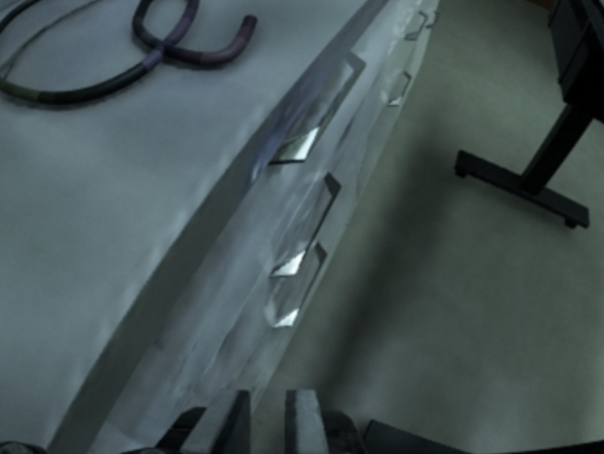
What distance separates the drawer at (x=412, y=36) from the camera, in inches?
29
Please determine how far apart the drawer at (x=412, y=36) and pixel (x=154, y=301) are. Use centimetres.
79
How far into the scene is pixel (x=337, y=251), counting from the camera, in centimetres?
120
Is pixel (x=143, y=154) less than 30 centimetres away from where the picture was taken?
Yes.
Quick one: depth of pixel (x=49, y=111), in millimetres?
200
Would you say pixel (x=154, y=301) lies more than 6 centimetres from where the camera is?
Yes.
